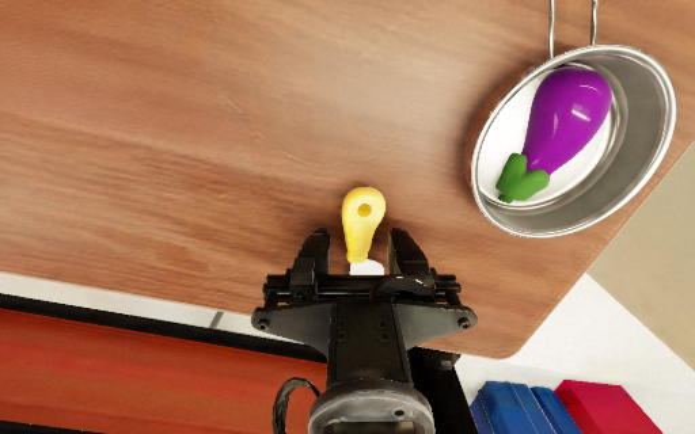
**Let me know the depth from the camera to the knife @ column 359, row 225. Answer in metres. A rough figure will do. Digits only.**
0.17

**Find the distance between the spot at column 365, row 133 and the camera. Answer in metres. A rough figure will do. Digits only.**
0.16

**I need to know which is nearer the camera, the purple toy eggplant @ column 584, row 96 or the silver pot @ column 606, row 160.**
purple toy eggplant

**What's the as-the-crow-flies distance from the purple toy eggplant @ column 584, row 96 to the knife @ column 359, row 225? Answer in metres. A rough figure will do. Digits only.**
0.13

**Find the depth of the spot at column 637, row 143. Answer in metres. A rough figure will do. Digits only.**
0.15

